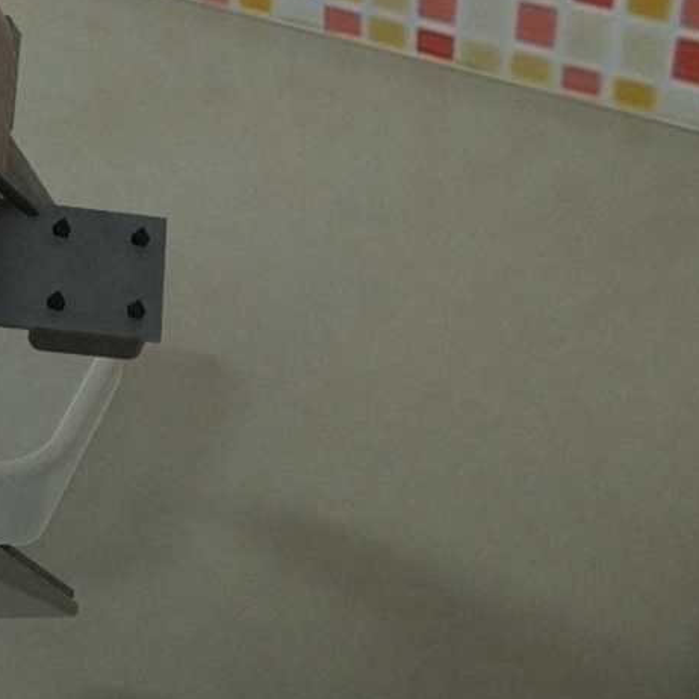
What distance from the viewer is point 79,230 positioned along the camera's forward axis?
0.333 m

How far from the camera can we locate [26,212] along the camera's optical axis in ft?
1.085

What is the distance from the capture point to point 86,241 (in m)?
0.333

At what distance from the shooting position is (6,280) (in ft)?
1.067

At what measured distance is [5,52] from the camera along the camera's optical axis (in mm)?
350

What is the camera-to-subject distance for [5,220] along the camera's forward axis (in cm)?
33.0

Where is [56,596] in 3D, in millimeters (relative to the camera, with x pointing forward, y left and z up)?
(400, 71, -60)

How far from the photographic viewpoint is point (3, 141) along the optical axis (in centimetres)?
34.7

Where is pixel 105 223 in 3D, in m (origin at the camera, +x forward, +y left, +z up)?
(0.335, 0.050, 0.026)

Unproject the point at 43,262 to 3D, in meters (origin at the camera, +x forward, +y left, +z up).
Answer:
(0.329, 0.061, 0.017)

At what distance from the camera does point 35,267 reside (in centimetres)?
32.8

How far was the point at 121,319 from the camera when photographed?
0.329 m
